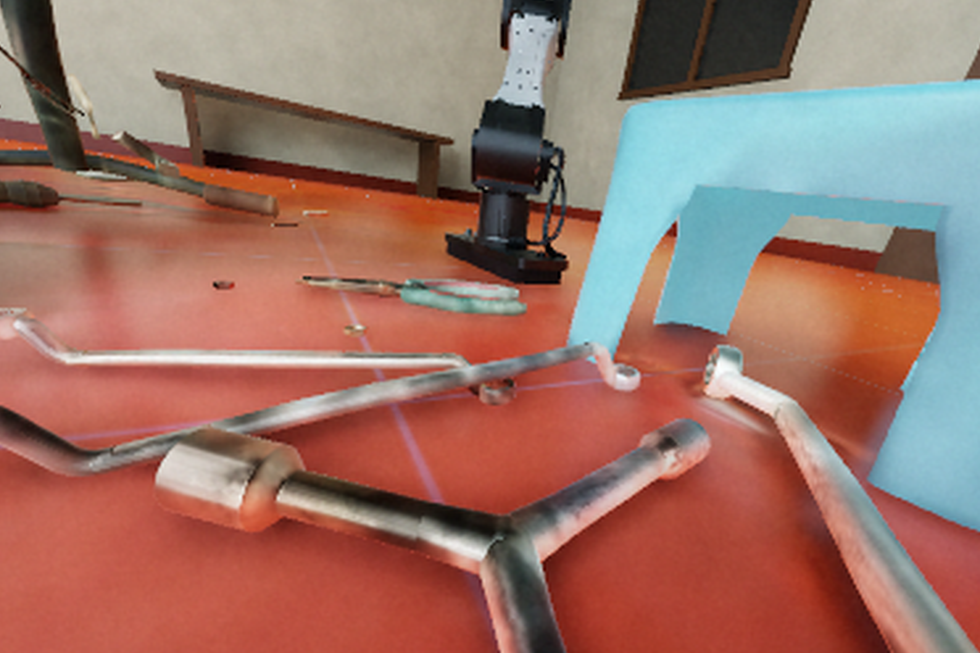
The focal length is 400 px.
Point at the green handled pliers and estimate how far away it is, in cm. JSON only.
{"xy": [504, 304], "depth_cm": 30.2}
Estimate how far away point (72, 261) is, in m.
0.28
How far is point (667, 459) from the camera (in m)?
0.13
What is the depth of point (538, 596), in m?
0.08
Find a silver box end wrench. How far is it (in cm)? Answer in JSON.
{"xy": [317, 359], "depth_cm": 16.0}
